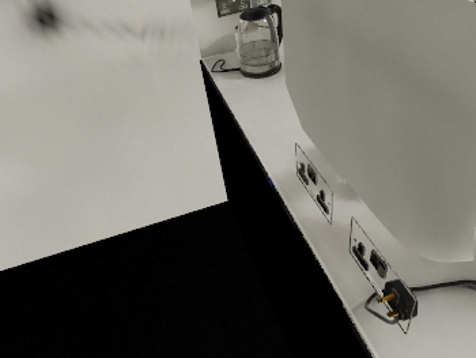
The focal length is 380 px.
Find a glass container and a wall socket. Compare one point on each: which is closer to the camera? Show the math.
Glass container: pixel (260, 29), depth ≈ 137.8 cm
Wall socket: pixel (361, 255), depth ≈ 58.4 cm
Depths: 58.4 < 137.8
Closer: wall socket
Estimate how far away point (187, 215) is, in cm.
219.3
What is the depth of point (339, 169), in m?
0.57
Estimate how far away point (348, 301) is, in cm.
73.2
